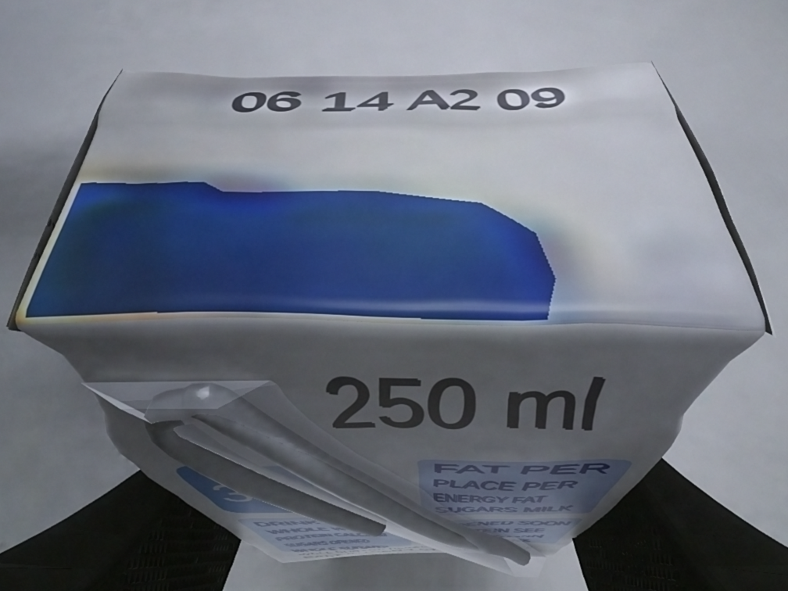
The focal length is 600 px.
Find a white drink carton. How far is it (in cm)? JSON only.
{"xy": [199, 267], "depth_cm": 5.2}
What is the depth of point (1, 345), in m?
0.240
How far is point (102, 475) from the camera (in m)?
0.212
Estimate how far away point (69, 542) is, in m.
0.073
